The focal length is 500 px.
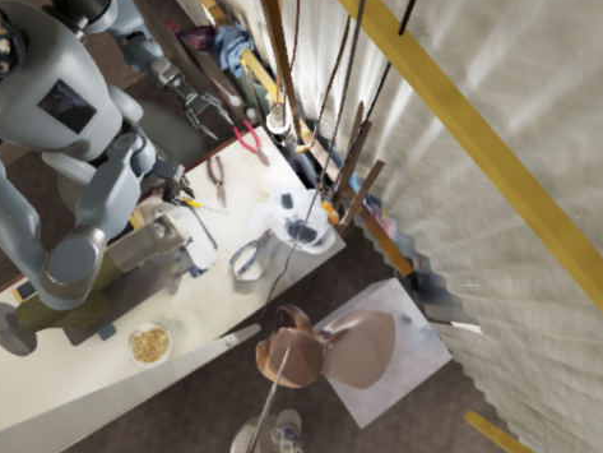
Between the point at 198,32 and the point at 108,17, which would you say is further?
the point at 198,32

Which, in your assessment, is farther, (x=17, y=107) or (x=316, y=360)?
(x=316, y=360)

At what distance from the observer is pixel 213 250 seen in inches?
59.25

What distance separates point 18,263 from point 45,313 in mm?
311

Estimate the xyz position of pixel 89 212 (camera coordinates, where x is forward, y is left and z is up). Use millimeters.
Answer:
(1065, 433, 30)

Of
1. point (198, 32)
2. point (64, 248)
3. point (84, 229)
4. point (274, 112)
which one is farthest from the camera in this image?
point (198, 32)

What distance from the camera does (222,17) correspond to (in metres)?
1.445

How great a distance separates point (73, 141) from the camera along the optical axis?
117.1 centimetres

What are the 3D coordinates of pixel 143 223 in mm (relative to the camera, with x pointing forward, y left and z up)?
(1512, 462, 10)

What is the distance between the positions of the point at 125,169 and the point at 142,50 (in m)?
0.397

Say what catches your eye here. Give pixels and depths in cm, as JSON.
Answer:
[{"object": "insole", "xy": [269, 248], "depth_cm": 150.2}, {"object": "brown bag", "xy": [291, 332], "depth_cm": 128.4}, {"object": "sewing machine", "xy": [157, 249], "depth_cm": 130.8}, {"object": "white bag", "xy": [293, 207], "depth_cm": 132.3}, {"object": "blue cloth", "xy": [233, 46], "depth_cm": 142.2}]

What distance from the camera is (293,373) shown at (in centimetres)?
131.3

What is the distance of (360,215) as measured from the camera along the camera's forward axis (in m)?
1.356

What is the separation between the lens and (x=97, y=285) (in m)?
1.279

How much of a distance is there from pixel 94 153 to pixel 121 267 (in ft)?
0.986

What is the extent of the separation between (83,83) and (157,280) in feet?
2.005

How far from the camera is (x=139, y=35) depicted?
4.489 feet

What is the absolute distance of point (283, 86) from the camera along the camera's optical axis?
1.024 metres
